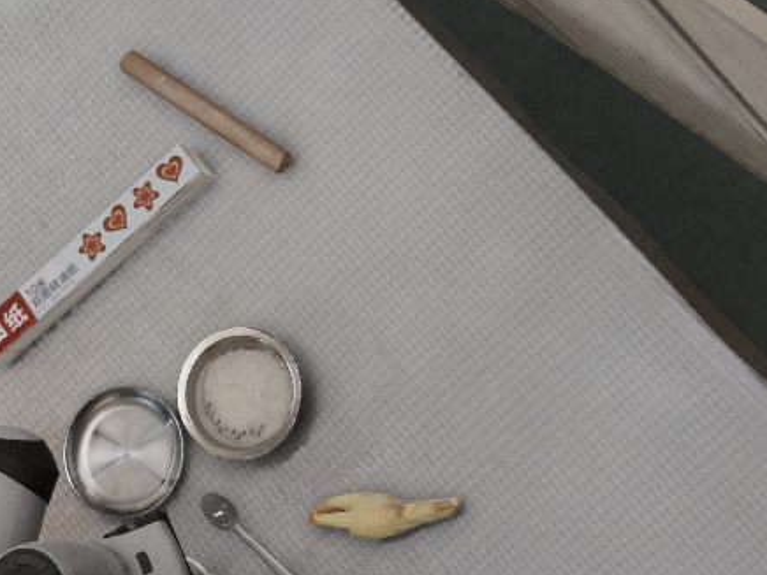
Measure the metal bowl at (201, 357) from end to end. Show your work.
True size ~ 13.7 cm
Edges: (238, 327), (238, 460)
Apparent size = 460 - 327 = 133 px
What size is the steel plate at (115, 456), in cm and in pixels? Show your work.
True size ~ 14.1 cm
Edges: (124, 385), (124, 518)
Apparent size = 518 - 385 = 133 px
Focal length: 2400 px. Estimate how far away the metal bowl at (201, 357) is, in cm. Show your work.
Depth = focal length * true size / apparent size = 2400 * 13.7 / 133 = 247.2 cm
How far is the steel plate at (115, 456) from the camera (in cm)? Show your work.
Depth = focal length * true size / apparent size = 2400 * 14.1 / 133 = 254.4 cm
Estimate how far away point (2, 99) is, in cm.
269.4
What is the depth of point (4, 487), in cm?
217.5
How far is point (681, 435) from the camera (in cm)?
232.2
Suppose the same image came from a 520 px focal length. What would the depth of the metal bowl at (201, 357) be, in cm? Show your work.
Depth = focal length * true size / apparent size = 520 * 13.7 / 133 = 53.6 cm
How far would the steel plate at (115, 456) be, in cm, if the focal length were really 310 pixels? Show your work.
Depth = focal length * true size / apparent size = 310 * 14.1 / 133 = 32.9 cm
